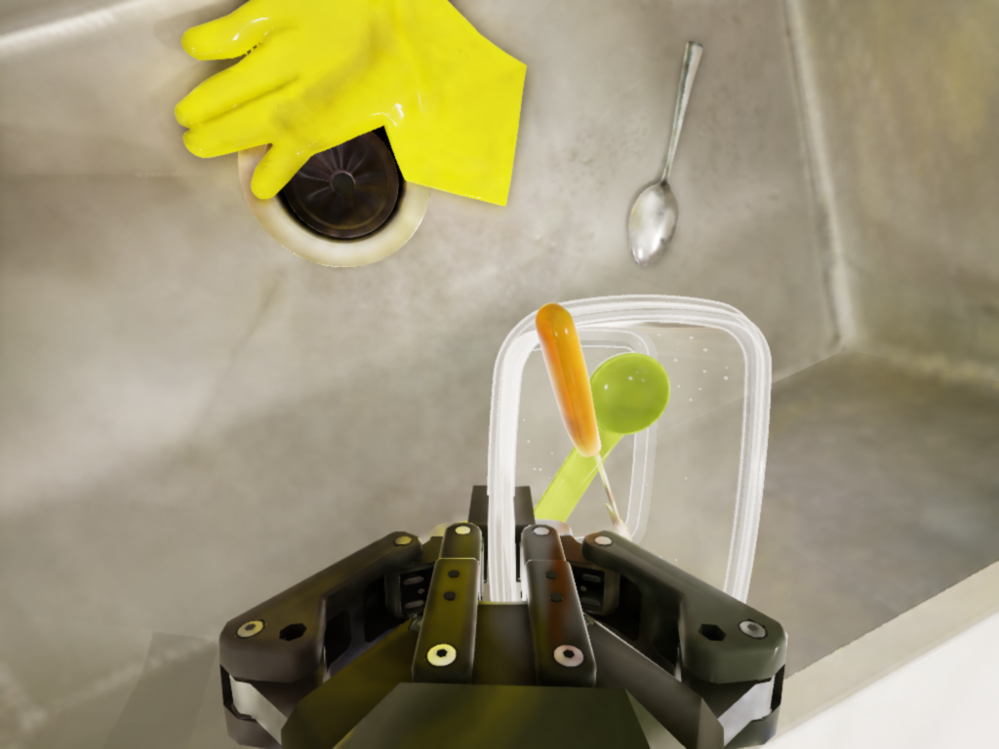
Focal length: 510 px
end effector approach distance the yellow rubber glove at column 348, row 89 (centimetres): 15.9
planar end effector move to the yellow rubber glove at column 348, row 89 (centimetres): left by 9.6, up by 20.6
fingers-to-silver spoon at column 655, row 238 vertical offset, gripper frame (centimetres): up by 11.8
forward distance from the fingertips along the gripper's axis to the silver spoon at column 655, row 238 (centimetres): 20.5
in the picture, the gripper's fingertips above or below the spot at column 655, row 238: below
